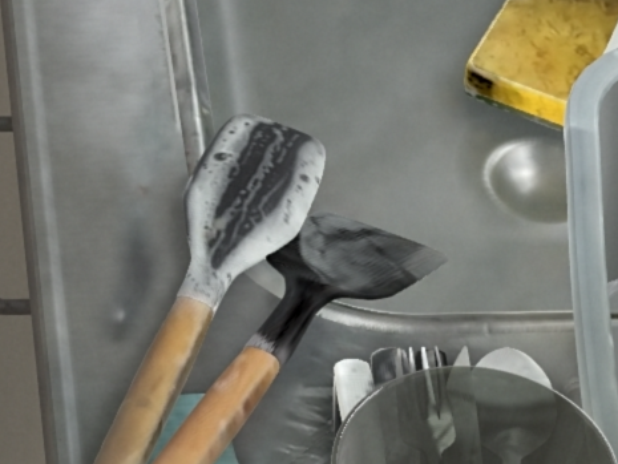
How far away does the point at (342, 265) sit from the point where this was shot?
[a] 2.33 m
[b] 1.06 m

[a]

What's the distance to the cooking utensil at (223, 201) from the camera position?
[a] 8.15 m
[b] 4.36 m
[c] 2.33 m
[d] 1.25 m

[c]

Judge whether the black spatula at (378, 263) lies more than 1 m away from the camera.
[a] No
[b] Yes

[b]

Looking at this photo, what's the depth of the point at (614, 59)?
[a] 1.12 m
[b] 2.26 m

[b]

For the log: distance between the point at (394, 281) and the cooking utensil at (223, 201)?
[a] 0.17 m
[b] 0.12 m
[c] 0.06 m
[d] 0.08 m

[d]

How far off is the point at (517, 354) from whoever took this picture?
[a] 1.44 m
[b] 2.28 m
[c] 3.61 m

[b]

